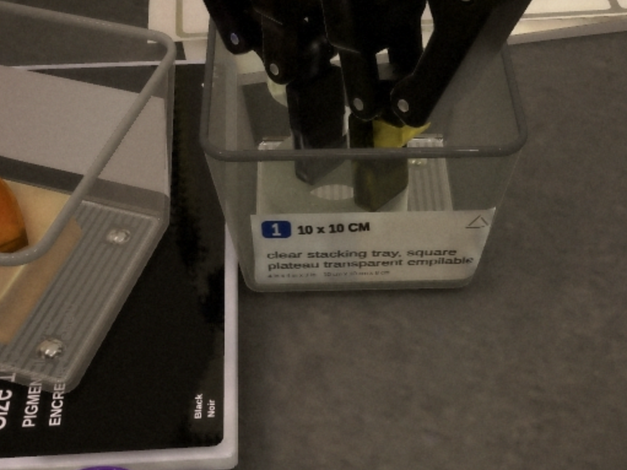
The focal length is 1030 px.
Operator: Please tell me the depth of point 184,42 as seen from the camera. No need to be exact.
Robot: 47 cm.
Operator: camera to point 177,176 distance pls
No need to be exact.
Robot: 39 cm.
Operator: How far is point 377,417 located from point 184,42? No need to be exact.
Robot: 21 cm.
